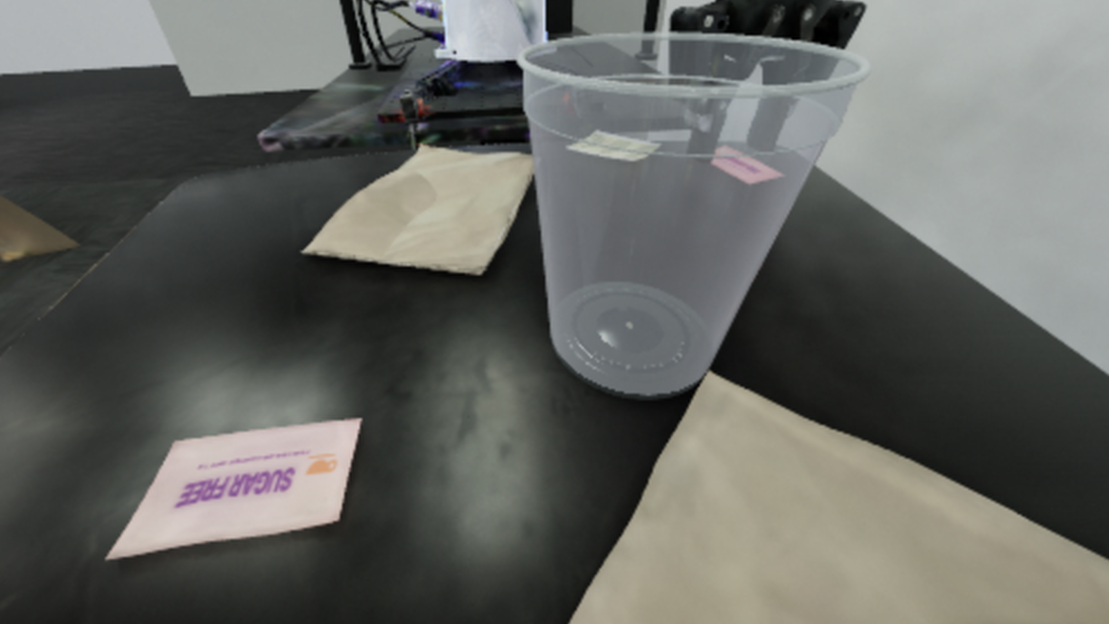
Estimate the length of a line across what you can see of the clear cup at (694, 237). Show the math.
Actual span: about 13.0 cm
Edge pixels: (694, 33), (694, 386)
Span in the image = 386 - 33 = 353 px
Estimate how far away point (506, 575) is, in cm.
11.2
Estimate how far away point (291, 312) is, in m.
0.20
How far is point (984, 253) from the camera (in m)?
0.78
